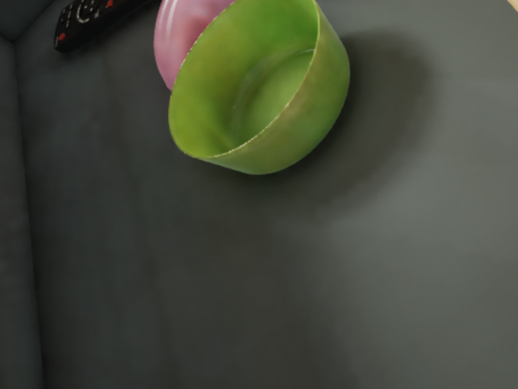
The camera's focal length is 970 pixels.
Q: How wide is the green bowl from the gripper's point of view in millimeters? Number only.
A: 118
Q: Find the depth of the green bowl. Measure in millimeters. Number only.
A: 625
